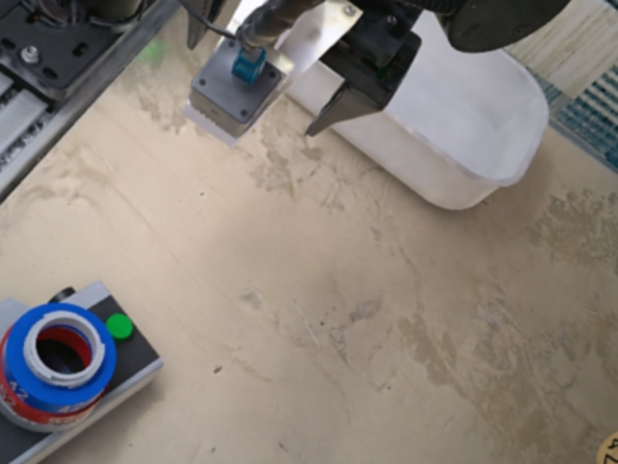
Operator: Please estimate how far the spot at pixel (215, 431) lies from the step ring @ (33, 386). Report lengths in centimeters.
Robot: 14.5
Operator: How far from the camera would you say the step ring @ (33, 386) is? Report lengths in centimeters.
Robot: 49.6
Operator: The spot at pixel (169, 234) is it farther from camera than the spot at pixel (516, 145)? Reply YES or NO.
Robot: NO
Operator: Checking: how far is the spot at pixel (215, 431) from my camera right now? Report lengths in centimeters.
Robot: 60.4
Operator: Is the spot at pixel (607, 243) nearer to the point the photo was taken from than the spot at pixel (50, 286)? Reply YES or NO.
Robot: NO
